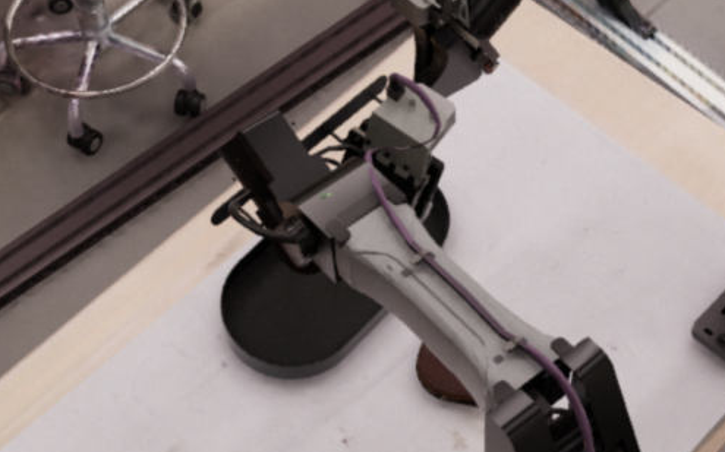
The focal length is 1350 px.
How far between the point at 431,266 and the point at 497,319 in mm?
61

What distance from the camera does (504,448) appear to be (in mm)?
879

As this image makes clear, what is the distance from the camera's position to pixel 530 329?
0.914 m

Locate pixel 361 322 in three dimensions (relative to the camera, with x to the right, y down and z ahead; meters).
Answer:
(-0.002, 0.104, 1.443)

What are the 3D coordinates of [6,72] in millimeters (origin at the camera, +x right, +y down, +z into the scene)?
(-634, -274, 2376)

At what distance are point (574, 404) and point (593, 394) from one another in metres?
0.022

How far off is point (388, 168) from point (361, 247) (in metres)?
0.179

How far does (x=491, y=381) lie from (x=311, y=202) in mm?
198

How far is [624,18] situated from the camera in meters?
2.439

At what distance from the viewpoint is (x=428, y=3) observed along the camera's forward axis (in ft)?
4.051

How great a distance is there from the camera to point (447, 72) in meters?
1.321

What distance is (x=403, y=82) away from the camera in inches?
41.65

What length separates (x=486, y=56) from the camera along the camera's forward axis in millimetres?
1334

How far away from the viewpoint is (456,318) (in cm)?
92.2

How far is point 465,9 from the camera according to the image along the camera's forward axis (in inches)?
49.56

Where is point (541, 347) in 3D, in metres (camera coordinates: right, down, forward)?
(0.119, 0.081, 0.902)

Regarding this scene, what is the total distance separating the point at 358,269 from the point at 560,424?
0.179 m
